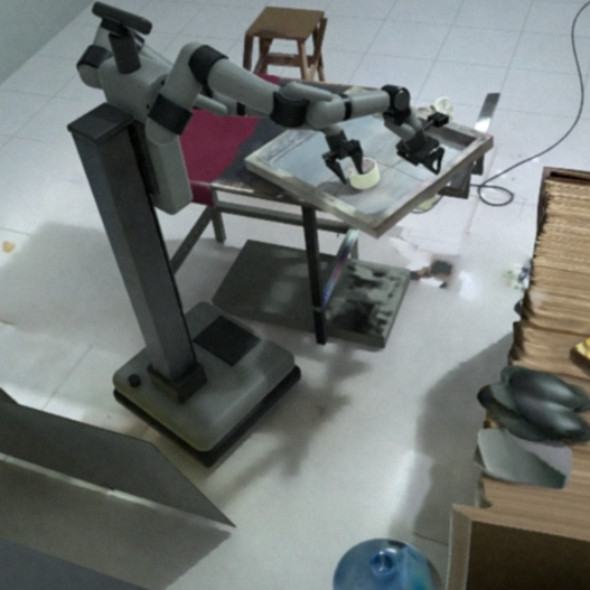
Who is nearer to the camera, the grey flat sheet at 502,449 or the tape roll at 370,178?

the grey flat sheet

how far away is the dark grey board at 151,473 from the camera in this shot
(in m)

2.10 m

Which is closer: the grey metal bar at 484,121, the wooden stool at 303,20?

the grey metal bar

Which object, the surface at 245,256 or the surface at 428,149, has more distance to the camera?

the surface at 245,256

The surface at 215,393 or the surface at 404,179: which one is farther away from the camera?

the surface at 215,393

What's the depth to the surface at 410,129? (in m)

1.96 m

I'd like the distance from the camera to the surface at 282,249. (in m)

3.25 m

